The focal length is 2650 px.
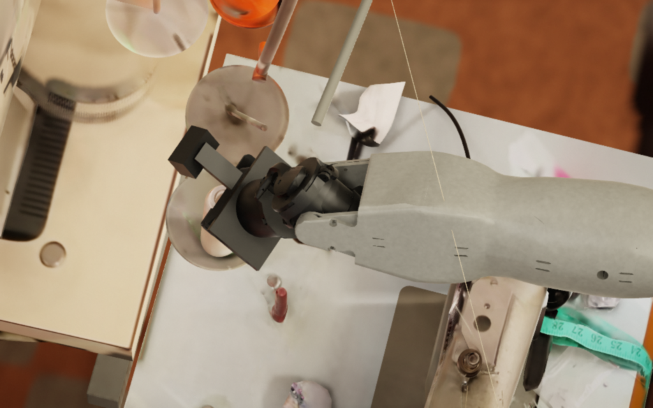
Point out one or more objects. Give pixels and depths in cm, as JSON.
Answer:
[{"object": "folded white paper", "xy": [365, 132], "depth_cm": 292.3}, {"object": "dull red spool pin", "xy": [278, 308], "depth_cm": 283.7}, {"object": "green measuring tape", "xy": [578, 337], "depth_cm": 283.5}]

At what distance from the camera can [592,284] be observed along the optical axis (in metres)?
2.388

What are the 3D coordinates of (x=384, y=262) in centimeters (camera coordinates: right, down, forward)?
(5.3, 5.4, 241.5)

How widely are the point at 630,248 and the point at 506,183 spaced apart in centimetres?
13.0

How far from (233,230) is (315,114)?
0.268 meters

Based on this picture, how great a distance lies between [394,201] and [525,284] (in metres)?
0.326

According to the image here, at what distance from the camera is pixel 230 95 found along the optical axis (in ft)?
9.035

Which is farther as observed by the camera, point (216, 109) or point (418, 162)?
point (216, 109)

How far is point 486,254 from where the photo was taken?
7.859 feet

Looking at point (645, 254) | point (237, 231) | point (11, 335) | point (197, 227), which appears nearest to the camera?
point (645, 254)

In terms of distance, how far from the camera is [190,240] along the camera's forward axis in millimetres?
2700

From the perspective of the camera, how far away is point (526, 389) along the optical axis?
9.200ft

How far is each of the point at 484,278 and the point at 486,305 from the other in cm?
2.7

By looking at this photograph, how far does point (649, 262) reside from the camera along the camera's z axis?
2368 mm

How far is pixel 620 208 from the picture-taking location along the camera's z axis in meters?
2.373

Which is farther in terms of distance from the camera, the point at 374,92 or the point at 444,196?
the point at 374,92

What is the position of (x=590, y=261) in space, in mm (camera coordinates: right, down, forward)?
(236, 51, 2372)

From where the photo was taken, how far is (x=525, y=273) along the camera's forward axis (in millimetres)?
2398
